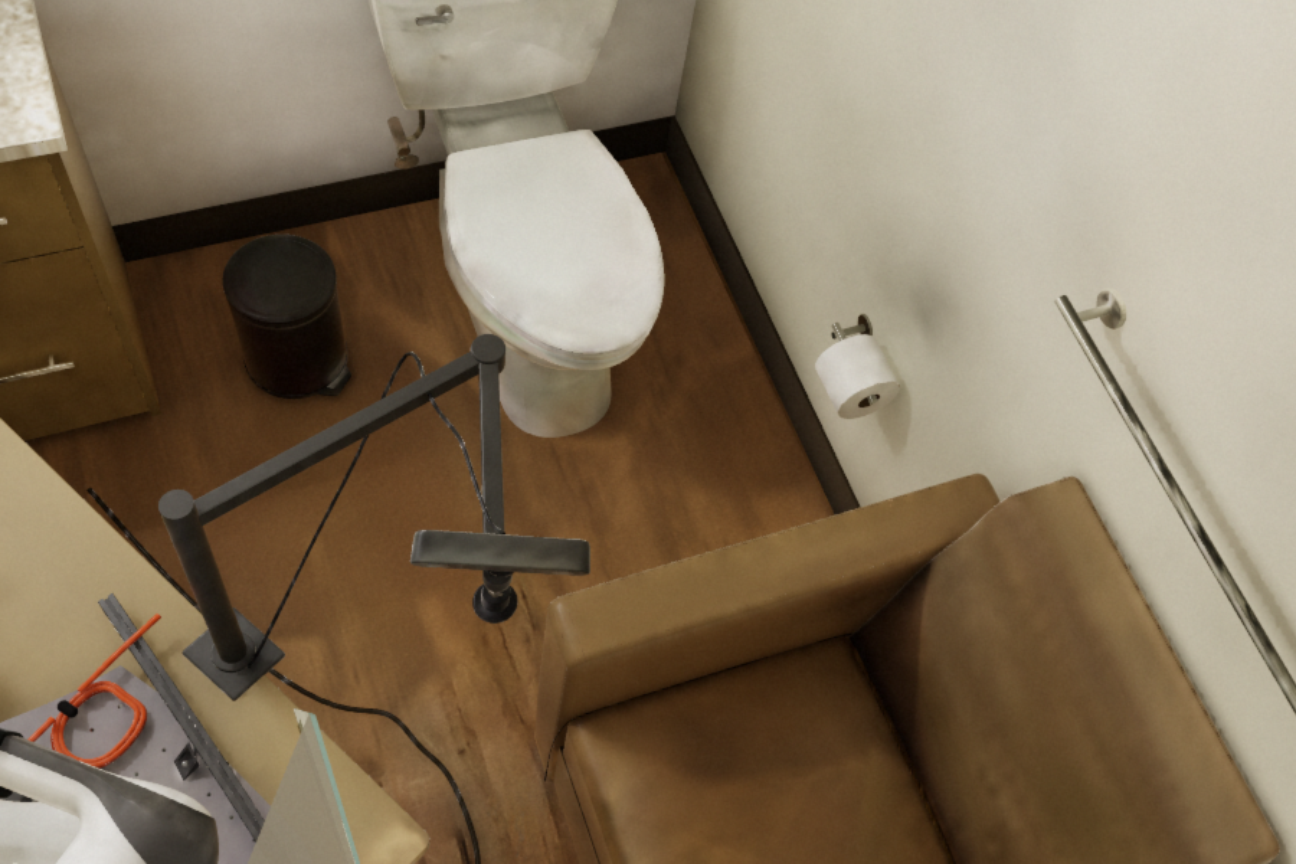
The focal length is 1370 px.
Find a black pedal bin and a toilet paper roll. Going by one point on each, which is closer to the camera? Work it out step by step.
Black pedal bin: pixel (310, 350), depth ≈ 266.2 cm
Toilet paper roll: pixel (851, 382), depth ≈ 236.4 cm
Compare the depths: 236.4 < 266.2
Closer: toilet paper roll
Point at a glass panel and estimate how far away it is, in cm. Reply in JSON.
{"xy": [297, 820], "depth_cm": 59.8}
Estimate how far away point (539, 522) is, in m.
2.738
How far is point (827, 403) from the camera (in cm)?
276.2
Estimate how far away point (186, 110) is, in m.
2.590
